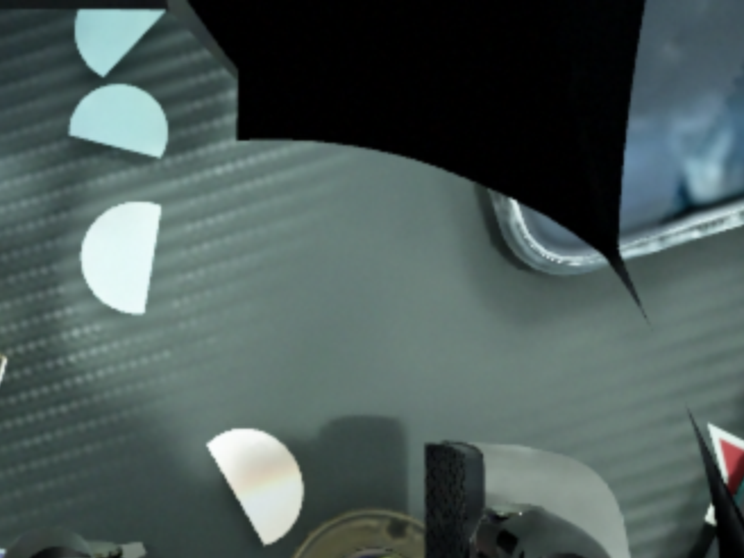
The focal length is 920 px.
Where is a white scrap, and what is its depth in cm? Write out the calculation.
Position in the image: (266, 457)
Opposite edges: (237, 429), (292, 524)
Apparent size = √((292 − 237)² + (524 − 429)²) = 110 px
Real size ≈ 2.2 cm
Depth = focal length × real size / apparent size = 920 × 2.2 / 110 = 18.4 cm
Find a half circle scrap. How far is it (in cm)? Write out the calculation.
Position in the image: (125, 232)
Opposite edges: (109, 305), (125, 204)
Apparent size = √((125 − 109)² + (305 − 204)²) = 102 px
Real size ≈ 2.1 cm
Depth = focal length × real size / apparent size = 920 × 2.1 / 102 = 18.9 cm
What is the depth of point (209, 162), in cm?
19.0
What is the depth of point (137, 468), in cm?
19.0
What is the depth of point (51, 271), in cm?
19.0
